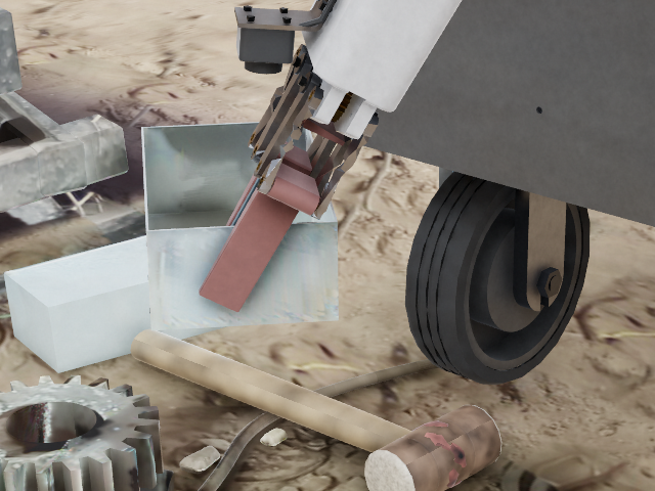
Q: What is the direct line distance between the wooden handled hammer at x=408, y=459 and the stone at x=275, y=433? (in feet)
A: 0.4 feet
Q: Distance between the spot at x=456, y=232 and the spot at x=614, y=42 please
(in feet)
A: 0.7 feet
Q: How far off is the stone at x=275, y=433 from whoever took this picture? (in feet)
A: 4.4 feet
Q: I want to know how far the wooden handled hammer at x=408, y=459 is from the camera. (in feet)
A: 4.1 feet
Q: How much distance separates the camera from the spot at x=470, y=214? (in feet)
A: 4.3 feet
Q: How much distance separates the camera from the spot at x=385, y=467? (in feet)
A: 4.1 feet
Q: the spot at x=442, y=237 further than 3 feet from cam
A: Yes
